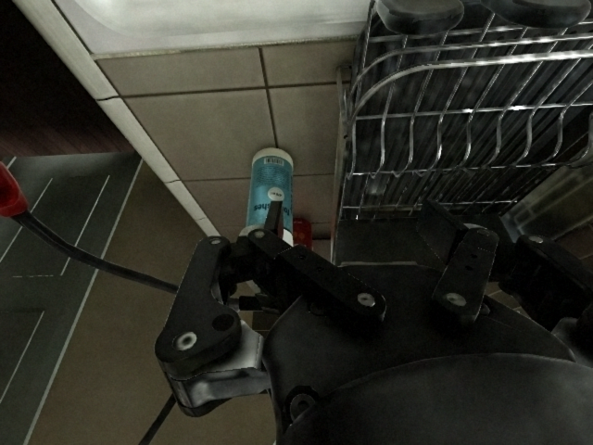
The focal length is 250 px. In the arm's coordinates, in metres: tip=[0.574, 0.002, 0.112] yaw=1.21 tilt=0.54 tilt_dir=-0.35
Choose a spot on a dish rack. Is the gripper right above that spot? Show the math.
Dish rack: pixel (556, 215)
Spot straight below the gripper: (327, 60)
Gap right in the picture ≈ 0.331 m
Gap up in the picture ≈ -0.157 m
Picture right, in the arm's axes = (cos(yaw), sin(yaw)) = (cos(1.21), sin(1.21)) = (0.353, 0.936)
Picture up, in the arm's axes = (-sin(yaw), cos(yaw)) = (-0.936, 0.353)
Move = gap right × picture right + gap up × picture up = 0.331 × (0.353, 0.936) + (-0.157) × (-0.936, 0.353) = (0.264, 0.254) m
New position = tip + move = (0.574, 0.002) + (0.264, 0.254) = (0.838, 0.256) m
Length of the move = √(0.264² + 0.254²) = 0.366 m
Lined up (within 0.02 m)? 0.366 ≥ 0.02, so no
